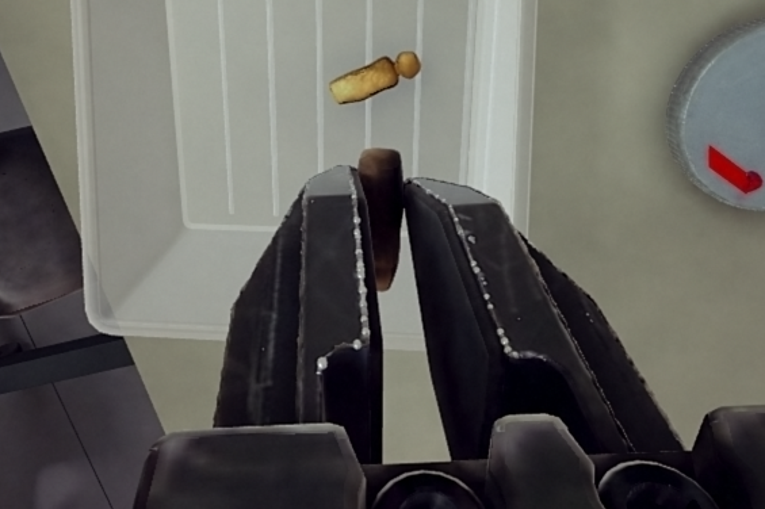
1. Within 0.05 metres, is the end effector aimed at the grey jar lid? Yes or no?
no
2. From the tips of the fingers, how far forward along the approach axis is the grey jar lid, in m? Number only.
0.053
